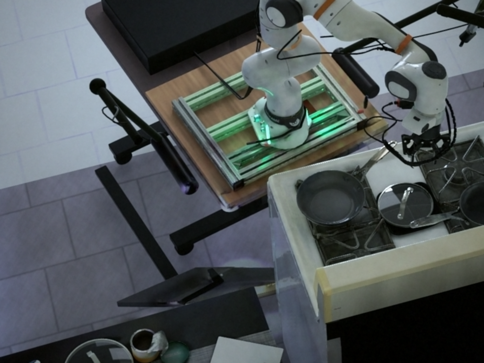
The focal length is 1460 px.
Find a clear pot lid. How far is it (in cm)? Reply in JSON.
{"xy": [405, 209], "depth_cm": 440.3}
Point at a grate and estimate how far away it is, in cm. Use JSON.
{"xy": [449, 180], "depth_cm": 444.6}
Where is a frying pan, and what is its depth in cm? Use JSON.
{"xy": [316, 203], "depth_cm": 442.4}
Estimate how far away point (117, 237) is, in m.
5.574
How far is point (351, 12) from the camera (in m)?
4.070
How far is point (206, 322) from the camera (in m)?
4.426
